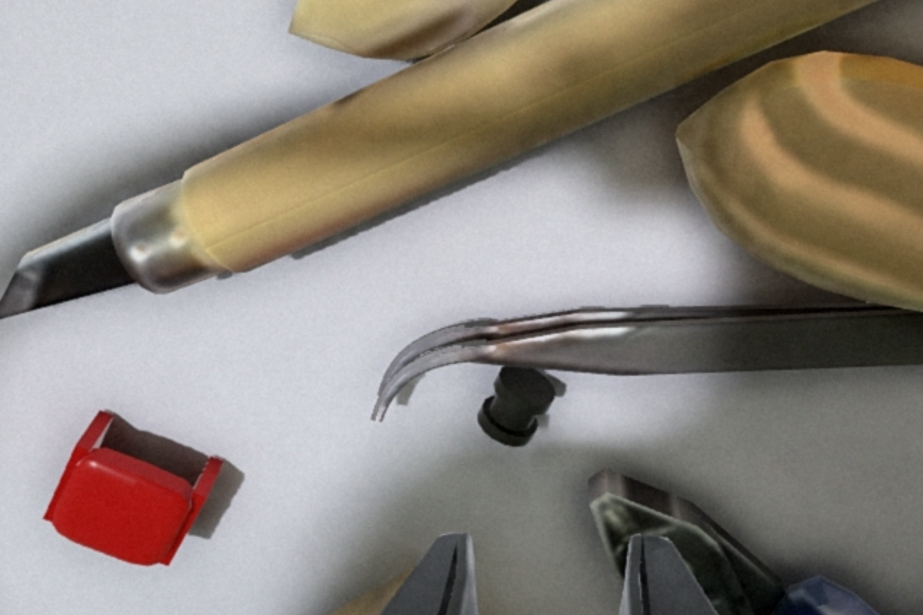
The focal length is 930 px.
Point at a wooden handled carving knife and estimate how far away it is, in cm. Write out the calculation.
Position in the image: (452, 100)
Edges: (534, 7), (585, 125)
Size in pixels = √((585 − 534)² + (125 − 7)²) = 129 px
True size ≈ 1.2 cm
Distance = focal length × true size / size in pixels = 930 × 1.2 / 129 = 8.7 cm
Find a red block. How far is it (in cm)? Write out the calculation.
Position in the image: (109, 489)
Edges: (66, 465), (192, 521)
Size in pixels = √((192 − 66)² + (521 − 465)²) = 138 px
True size ≈ 1.7 cm
Distance = focal length × true size / size in pixels = 930 × 1.7 / 138 = 11.5 cm
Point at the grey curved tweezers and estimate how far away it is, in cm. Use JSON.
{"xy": [749, 347], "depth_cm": 11.1}
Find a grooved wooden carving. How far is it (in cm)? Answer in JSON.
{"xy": [758, 154], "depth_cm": 8.8}
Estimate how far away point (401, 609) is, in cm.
7.8
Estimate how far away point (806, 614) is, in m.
0.131
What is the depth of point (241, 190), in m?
0.092
